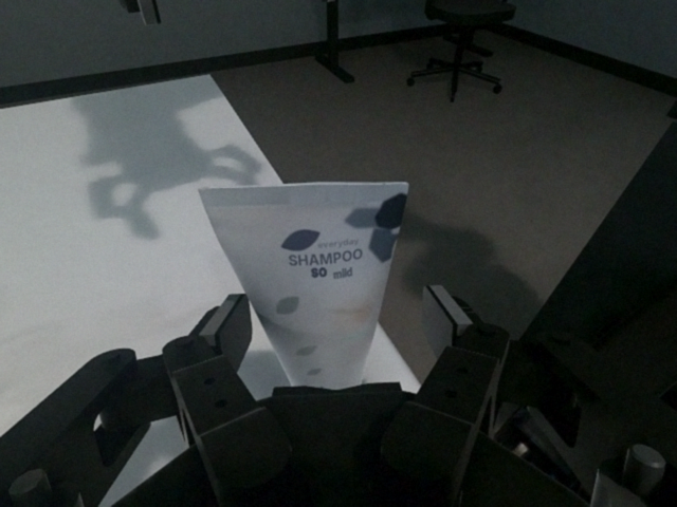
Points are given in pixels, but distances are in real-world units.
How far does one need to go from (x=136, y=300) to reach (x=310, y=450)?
0.805ft

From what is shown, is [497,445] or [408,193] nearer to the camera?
[497,445]

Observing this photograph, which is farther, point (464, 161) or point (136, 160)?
point (464, 161)

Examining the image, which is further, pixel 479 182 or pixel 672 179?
pixel 479 182

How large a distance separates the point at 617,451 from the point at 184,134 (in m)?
0.49

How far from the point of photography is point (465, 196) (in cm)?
159.2

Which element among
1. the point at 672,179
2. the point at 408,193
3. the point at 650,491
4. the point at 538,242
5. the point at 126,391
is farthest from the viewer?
the point at 408,193

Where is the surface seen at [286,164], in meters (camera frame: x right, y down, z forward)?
(-0.269, -0.460, 1.796)

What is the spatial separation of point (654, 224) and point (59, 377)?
0.72m

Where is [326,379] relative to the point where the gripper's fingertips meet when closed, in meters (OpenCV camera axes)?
(-0.005, 0.033, 0.005)

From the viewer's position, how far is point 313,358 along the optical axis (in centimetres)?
14.3

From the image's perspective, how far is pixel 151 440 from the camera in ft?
0.64

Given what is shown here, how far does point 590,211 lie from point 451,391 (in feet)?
5.93

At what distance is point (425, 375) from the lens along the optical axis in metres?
1.01

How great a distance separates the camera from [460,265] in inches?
51.19

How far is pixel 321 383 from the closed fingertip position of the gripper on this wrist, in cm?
3.7

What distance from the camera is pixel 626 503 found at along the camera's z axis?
0.199 ft

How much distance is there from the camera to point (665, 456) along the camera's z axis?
0.06m

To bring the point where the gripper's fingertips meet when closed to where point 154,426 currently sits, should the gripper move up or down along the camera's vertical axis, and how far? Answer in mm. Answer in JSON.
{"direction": "down", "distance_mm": 75}

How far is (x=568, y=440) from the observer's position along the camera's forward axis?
88 mm

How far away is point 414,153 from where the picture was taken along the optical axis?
6.100 ft

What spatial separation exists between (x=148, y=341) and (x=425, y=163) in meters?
1.74

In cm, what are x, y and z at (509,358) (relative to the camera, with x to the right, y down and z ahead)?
(4.8, 3.0, 9.9)

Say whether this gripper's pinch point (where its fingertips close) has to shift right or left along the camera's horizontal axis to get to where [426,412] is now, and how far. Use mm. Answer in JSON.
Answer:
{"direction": "right", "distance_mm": 17}

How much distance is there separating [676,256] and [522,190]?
1211mm

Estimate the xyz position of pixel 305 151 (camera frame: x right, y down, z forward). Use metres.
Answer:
(-0.180, -0.550, 1.883)

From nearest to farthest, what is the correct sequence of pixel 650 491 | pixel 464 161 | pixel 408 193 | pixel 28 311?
pixel 650 491
pixel 28 311
pixel 408 193
pixel 464 161
